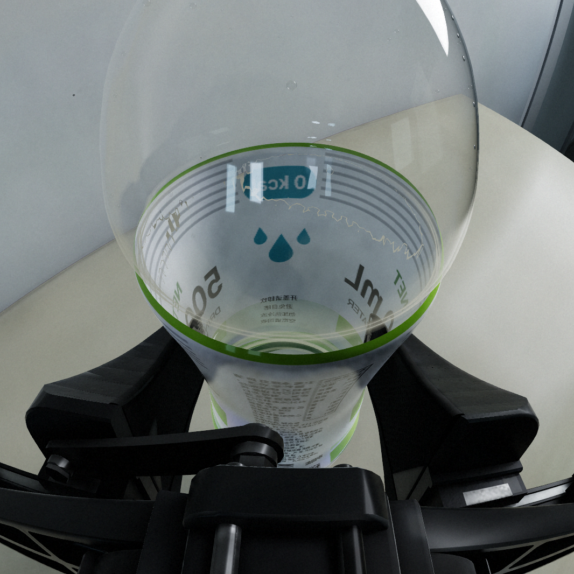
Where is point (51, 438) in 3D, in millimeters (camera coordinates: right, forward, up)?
(-48, 57, -31)

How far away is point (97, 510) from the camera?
1.58 inches

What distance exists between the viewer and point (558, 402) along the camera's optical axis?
0.229m

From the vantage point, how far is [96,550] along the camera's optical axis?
5.0 centimetres

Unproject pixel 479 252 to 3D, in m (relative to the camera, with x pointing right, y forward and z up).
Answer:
(0.197, 0.325, 0.036)

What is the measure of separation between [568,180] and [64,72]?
64.7cm

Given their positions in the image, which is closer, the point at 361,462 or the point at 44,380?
the point at 361,462

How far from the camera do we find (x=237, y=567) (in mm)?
25

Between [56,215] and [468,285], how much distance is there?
0.394 m

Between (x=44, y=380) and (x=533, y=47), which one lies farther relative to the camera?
(x=533, y=47)

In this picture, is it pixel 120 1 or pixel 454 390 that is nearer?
pixel 454 390

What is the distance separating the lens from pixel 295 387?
0.066 meters

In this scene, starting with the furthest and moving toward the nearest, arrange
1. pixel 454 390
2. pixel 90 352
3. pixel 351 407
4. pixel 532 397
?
pixel 90 352
pixel 532 397
pixel 351 407
pixel 454 390

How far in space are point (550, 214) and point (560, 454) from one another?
1.001 feet

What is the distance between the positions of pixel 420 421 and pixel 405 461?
1.6 cm

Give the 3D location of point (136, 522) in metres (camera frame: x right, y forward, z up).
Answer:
(-0.020, 0.037, -0.032)

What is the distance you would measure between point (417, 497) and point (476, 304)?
26.5 centimetres

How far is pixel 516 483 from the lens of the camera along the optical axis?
0.060 m

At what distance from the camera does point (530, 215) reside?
36.1 centimetres

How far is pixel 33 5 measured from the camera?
0.150 m

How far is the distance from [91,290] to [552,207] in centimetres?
55.9

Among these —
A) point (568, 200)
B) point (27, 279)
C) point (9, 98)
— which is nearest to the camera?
point (9, 98)

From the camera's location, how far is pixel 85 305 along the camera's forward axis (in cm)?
29.9
